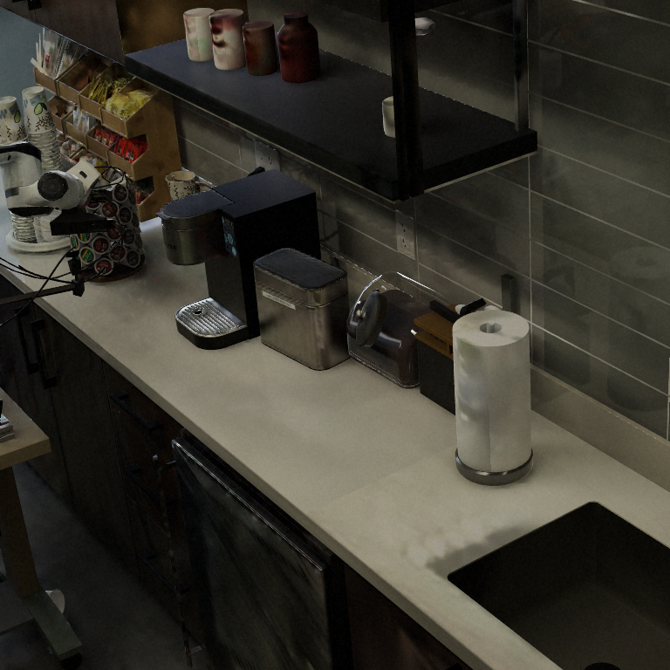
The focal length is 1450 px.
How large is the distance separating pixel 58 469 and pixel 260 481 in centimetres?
147.2

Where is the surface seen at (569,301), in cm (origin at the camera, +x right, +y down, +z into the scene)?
(47.8, -6.9, 296.0)

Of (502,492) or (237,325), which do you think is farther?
(237,325)

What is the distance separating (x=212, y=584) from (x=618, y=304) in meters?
1.204

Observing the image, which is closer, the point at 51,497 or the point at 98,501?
the point at 98,501

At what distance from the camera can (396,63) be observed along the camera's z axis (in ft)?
8.495

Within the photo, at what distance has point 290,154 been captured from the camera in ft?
12.243

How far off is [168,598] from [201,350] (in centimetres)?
75.5

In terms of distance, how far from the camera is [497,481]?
2.926 metres

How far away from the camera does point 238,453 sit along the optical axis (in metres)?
3.118

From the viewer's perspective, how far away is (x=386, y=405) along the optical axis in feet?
10.638

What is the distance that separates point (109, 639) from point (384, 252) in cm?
133.5

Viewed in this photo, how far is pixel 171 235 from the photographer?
3.460 m

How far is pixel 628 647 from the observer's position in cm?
277.5

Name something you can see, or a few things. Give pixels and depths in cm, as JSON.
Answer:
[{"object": "gray metal storage box", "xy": [320, 302], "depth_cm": 331.8}, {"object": "paper towel roll", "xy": [497, 399], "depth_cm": 283.9}, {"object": "black coffee machine", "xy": [235, 209], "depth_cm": 344.4}]

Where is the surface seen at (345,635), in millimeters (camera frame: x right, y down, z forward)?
(21, 615, 2970)

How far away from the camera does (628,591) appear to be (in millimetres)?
2875

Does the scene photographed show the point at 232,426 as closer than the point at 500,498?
No
